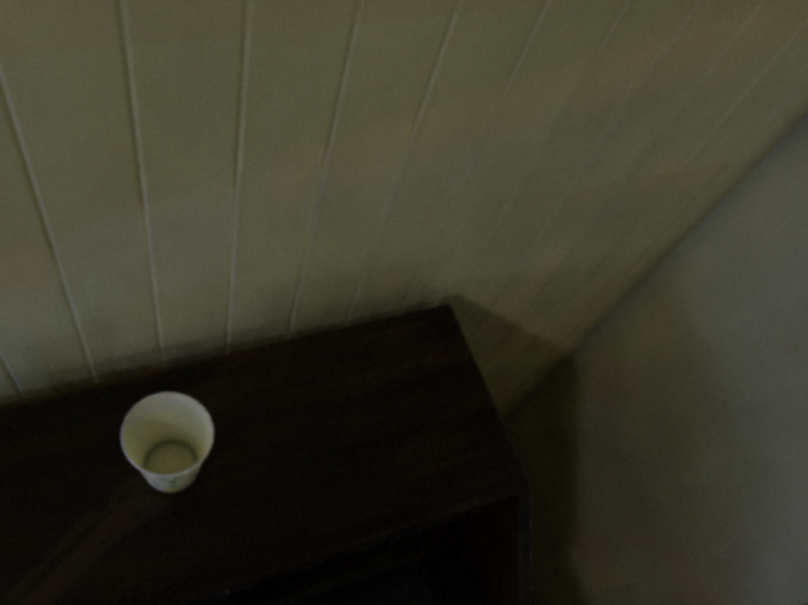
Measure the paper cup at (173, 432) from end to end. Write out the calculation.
Actual size ≈ 9.1 cm
Opposite edges: (137, 469), (201, 405)
Size in the image = √((201 − 137)² + (469 − 405)²) = 91 px
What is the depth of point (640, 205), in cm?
100.3
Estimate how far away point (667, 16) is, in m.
0.666
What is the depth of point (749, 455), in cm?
114.7
